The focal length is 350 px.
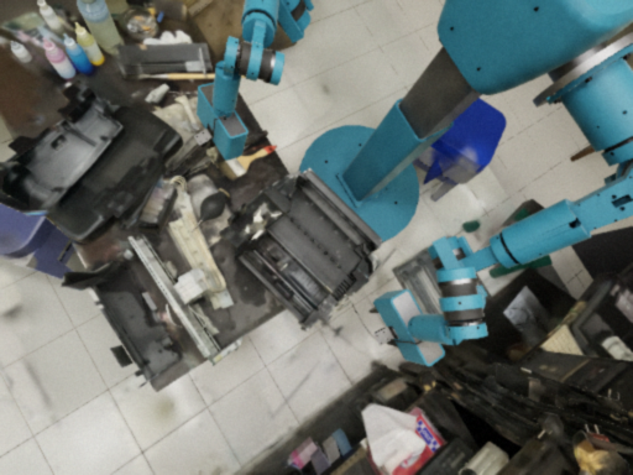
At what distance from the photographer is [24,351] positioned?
1412 millimetres

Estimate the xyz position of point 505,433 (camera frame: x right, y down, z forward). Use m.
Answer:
(0.421, 0.438, 0.791)

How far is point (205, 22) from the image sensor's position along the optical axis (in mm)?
1477

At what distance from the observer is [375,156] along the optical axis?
4.052ft

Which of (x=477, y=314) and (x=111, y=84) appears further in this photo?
(x=111, y=84)

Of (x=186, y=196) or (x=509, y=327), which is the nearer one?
(x=186, y=196)

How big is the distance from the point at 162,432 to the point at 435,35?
259.2 cm

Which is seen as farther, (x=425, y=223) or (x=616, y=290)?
(x=425, y=223)

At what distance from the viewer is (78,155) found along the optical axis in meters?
0.85

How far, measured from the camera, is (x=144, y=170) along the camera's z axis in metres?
0.84

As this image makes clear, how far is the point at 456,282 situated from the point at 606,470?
0.36m

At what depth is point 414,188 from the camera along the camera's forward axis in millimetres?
1616

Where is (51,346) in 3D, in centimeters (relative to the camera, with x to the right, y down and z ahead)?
(-107.5, 44.4, 143.6)

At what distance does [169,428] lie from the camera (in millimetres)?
1467

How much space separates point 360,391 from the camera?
1.44 metres

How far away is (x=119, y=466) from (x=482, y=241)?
79.00 inches

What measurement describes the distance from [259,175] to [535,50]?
0.69m
